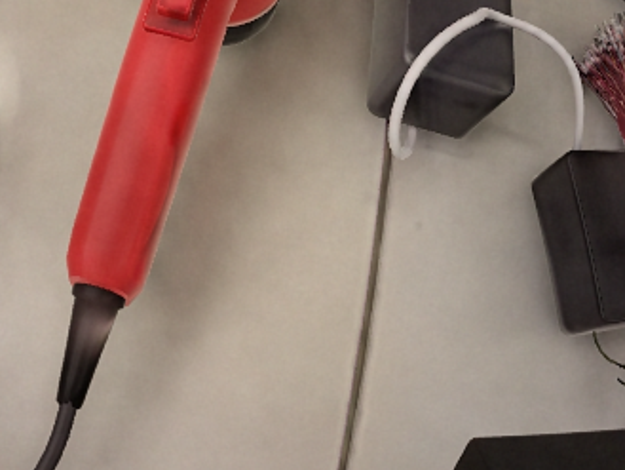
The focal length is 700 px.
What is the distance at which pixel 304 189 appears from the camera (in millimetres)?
302

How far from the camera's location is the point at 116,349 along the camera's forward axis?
265mm

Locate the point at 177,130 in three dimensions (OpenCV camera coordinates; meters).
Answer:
(-0.043, -0.034, 0.220)

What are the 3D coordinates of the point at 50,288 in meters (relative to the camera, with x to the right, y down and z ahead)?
(-0.105, 0.021, 0.265)

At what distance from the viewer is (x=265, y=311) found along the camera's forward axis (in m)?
0.282

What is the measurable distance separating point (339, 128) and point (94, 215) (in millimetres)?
139

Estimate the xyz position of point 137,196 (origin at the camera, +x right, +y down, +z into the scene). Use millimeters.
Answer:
(-54, -12, 211)

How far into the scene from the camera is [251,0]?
28.0 cm

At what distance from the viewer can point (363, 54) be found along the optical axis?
32.9cm

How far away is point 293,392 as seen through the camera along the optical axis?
275 mm

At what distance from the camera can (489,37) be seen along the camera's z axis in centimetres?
29.1

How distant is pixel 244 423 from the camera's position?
267 mm

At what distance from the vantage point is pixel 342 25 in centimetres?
33.2
